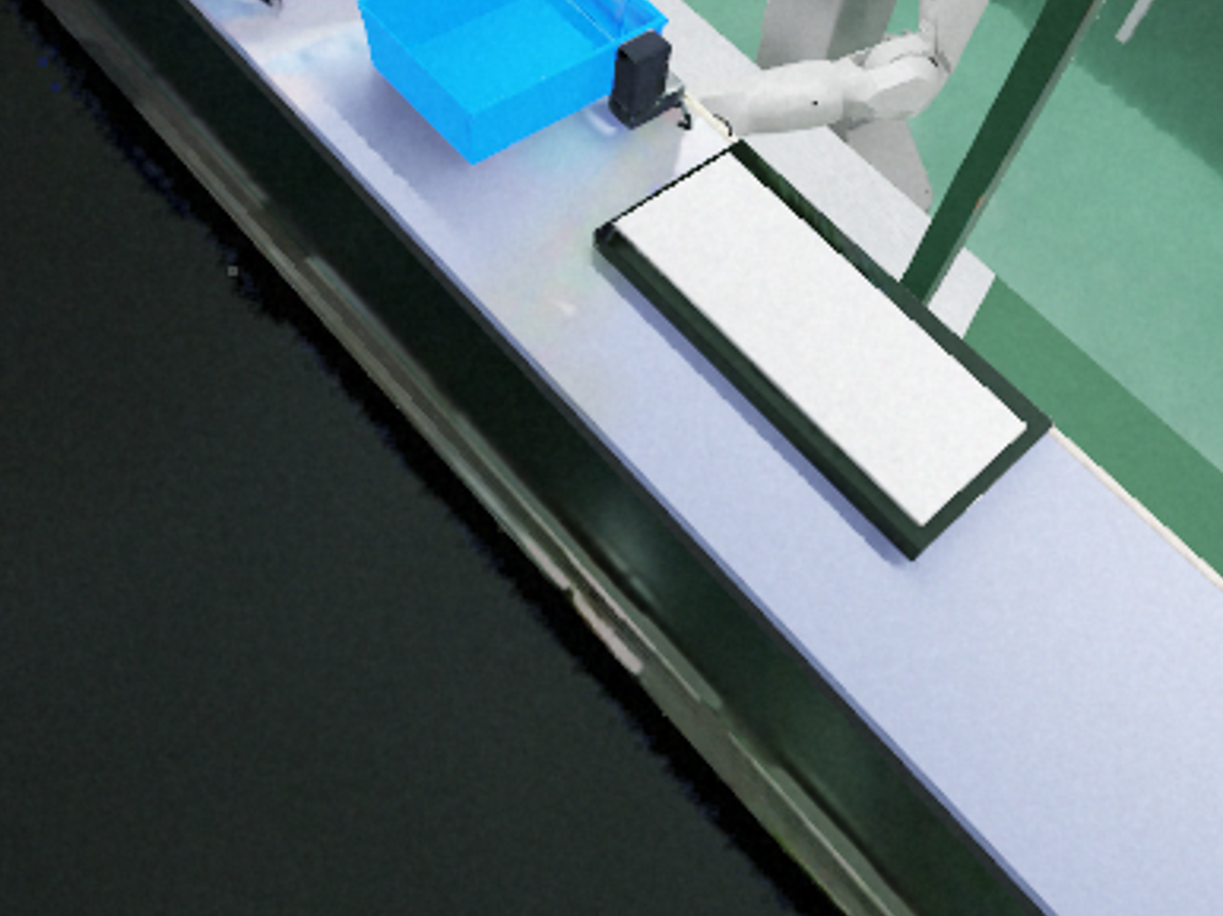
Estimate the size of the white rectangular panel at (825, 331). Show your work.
True size ≈ 50.1 cm
Endpoints: (675, 184), (972, 476)
Size in pixels = √((972 − 675)² + (476 − 184)²) = 417 px
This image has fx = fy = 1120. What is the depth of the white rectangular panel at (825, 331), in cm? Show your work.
Distance from the camera = focal length × true size ÷ size in pixels = 1120 × 50.1 ÷ 417 = 134.6 cm
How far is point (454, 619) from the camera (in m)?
1.512
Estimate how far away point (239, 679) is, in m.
1.426
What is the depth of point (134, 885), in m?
1.291
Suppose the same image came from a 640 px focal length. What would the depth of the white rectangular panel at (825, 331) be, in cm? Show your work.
Distance from the camera = focal length × true size ÷ size in pixels = 640 × 50.1 ÷ 417 = 76.9 cm
